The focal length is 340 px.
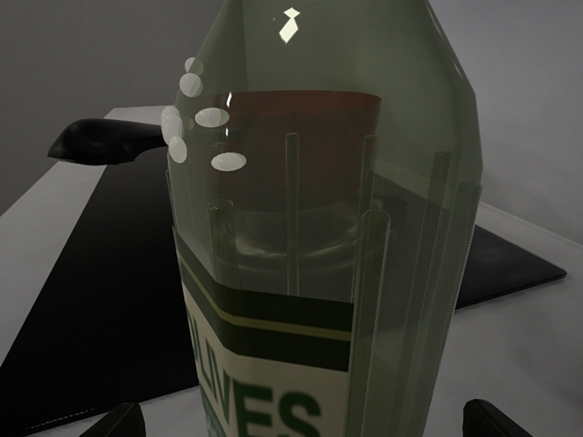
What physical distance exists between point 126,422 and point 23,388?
167mm

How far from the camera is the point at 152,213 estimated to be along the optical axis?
418 mm

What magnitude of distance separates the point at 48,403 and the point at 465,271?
0.310 m

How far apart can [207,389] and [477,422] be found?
6.6 centimetres

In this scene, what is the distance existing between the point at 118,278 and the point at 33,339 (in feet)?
0.247

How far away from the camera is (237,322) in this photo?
4.3 cm

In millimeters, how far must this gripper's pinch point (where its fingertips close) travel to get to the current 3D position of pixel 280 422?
47

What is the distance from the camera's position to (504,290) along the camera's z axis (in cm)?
27.0

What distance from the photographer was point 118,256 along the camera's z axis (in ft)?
1.071

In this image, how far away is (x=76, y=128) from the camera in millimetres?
128

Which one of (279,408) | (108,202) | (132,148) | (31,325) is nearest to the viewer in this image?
(279,408)

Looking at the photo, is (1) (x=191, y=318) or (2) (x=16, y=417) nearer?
(1) (x=191, y=318)

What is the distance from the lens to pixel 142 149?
14.4 centimetres

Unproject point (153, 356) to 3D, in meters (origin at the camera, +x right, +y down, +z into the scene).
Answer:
(-0.087, 0.087, 0.214)

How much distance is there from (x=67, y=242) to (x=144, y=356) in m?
0.208

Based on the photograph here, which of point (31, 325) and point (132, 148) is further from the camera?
point (31, 325)

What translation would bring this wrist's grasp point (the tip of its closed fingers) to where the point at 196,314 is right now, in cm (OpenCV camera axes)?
(-1.9, -3.7, -3.3)

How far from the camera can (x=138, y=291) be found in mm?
275

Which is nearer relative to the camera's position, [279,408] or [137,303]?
[279,408]

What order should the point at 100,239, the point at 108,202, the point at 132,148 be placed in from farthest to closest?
1. the point at 108,202
2. the point at 100,239
3. the point at 132,148

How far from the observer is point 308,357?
43mm

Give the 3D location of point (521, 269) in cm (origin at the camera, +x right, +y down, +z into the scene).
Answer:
(20.2, 4.5, 29.5)

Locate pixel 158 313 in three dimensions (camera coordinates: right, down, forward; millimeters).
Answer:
(-99, 71, 250)

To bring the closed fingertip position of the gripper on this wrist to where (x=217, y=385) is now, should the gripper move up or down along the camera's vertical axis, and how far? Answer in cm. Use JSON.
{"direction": "up", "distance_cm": 2.5}

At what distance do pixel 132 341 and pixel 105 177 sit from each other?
0.410 meters

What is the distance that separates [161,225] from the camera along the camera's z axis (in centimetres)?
38.6

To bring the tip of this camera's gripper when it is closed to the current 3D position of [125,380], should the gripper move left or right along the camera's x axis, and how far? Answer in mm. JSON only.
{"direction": "left", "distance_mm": 100}
